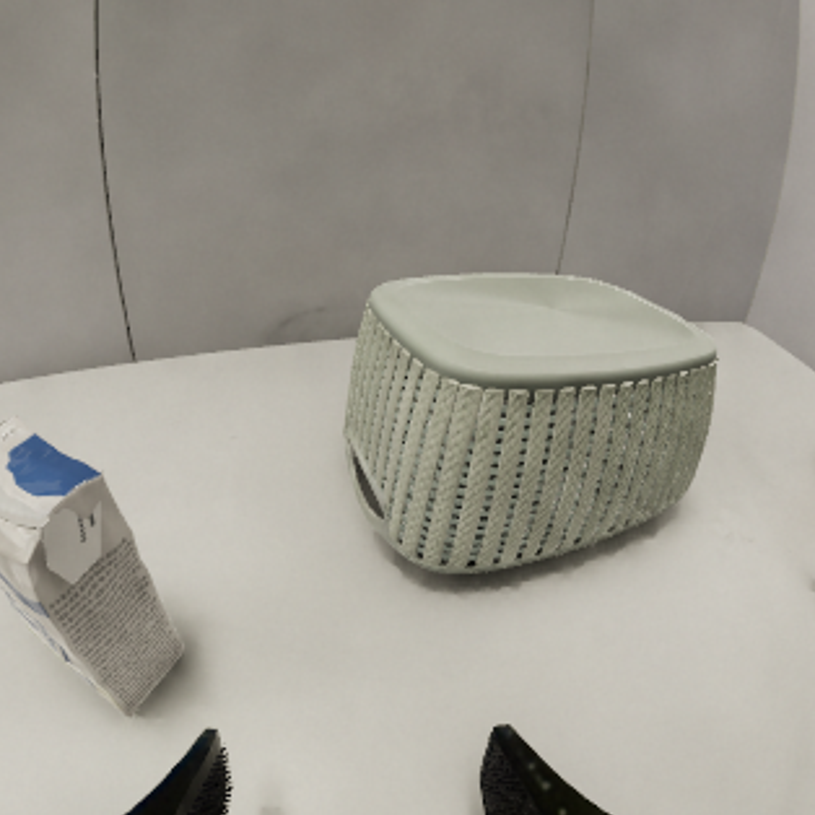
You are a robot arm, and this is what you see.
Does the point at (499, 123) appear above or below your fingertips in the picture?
above
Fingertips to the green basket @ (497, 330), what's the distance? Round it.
17 cm
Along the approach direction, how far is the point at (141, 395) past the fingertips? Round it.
26 cm
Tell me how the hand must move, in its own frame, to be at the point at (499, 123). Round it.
13 cm to the right, then 31 cm up, then 27 cm forward
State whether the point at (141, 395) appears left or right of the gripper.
left
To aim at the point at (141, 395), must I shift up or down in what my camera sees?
up
